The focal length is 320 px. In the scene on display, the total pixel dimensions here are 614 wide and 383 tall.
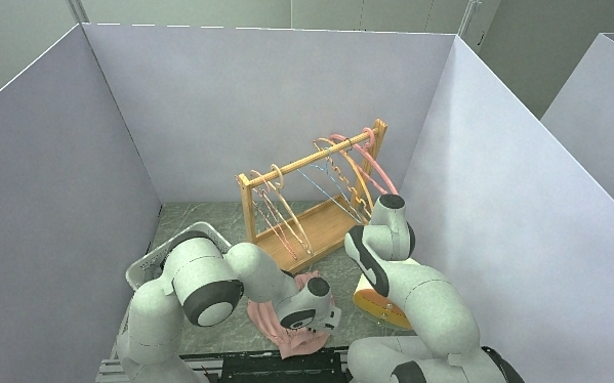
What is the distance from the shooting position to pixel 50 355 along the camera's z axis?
0.875m

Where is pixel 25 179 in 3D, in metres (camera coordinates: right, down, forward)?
(-0.690, -0.029, 0.793)

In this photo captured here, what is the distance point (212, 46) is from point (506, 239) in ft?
3.481

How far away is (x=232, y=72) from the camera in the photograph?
1.131m

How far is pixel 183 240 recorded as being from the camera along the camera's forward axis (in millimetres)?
690

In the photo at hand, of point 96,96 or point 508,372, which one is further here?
point 96,96

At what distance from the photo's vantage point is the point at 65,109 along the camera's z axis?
93.0 cm

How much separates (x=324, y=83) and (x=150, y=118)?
68.6 cm

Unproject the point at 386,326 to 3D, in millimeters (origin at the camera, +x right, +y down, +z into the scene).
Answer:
(297, 499, 1185)

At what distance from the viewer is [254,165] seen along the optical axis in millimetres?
1453

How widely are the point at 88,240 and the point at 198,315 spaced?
670 millimetres

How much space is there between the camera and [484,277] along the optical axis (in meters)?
0.948

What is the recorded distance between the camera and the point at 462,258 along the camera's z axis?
3.481 ft

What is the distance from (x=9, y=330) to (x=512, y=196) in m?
1.257

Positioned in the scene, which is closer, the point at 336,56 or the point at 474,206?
the point at 474,206

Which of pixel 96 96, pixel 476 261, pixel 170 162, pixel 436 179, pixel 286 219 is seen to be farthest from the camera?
pixel 286 219

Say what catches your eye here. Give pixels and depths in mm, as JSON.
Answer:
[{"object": "cream hanger", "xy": [277, 187], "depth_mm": 1025}, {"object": "thick pink hanger", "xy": [364, 153], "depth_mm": 1176}]

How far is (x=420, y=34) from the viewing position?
3.484 ft
